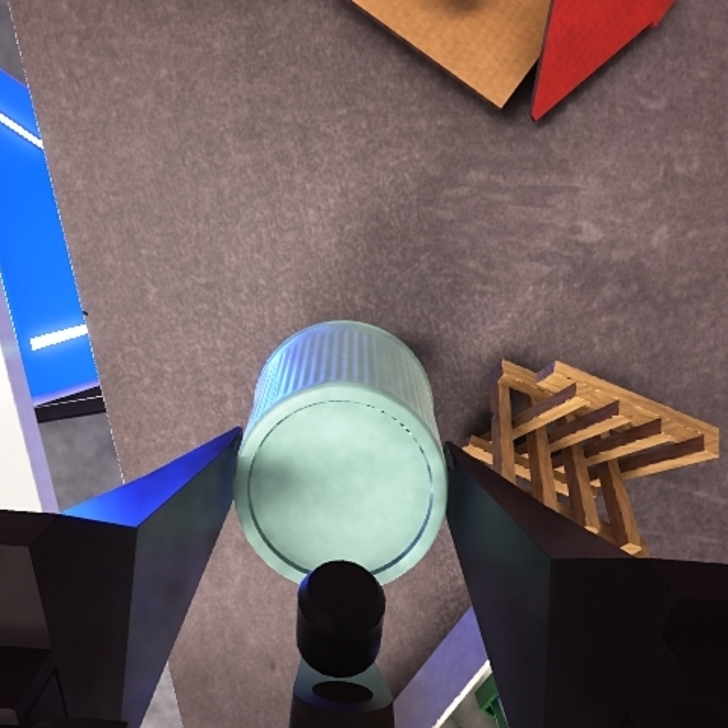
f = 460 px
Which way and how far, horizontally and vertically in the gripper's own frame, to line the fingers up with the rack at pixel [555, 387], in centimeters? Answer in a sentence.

Move the gripper 9.5 centimetres to the right and 1.1 centimetres down.

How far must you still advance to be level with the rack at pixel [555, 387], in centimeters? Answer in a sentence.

The forward offset of the rack from the gripper's fingertips along the tool axis is 7.6 centimetres.

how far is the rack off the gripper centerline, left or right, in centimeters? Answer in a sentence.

The left/right displacement of the rack relative to the tool tip is 9.5 centimetres to the right.

